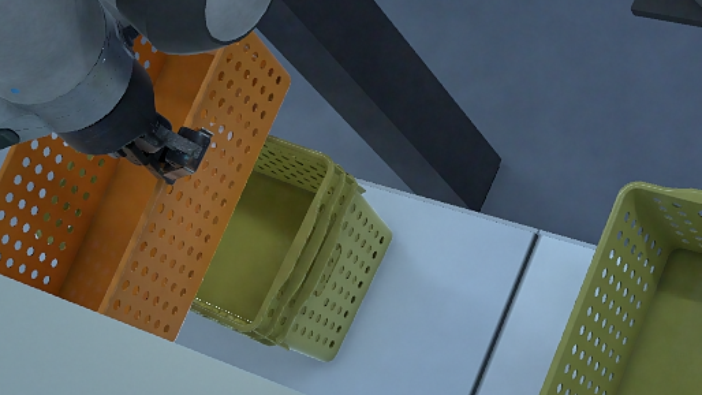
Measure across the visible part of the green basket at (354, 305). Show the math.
Physical size ~ 14.6 cm
Edge pixels: (291, 349), (372, 209)
Apparent size = sqrt((372 - 291)**2 + (349 - 209)**2) = 162 px
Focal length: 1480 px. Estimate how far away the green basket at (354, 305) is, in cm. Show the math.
Depth = focal length * physical size / apparent size = 1480 * 14.6 / 162 = 133.4 cm
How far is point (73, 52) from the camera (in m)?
0.899
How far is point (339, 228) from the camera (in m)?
1.275
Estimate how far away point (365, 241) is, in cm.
133.5
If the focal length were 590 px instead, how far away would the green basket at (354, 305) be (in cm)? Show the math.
Depth = focal length * physical size / apparent size = 590 * 14.6 / 162 = 53.2 cm
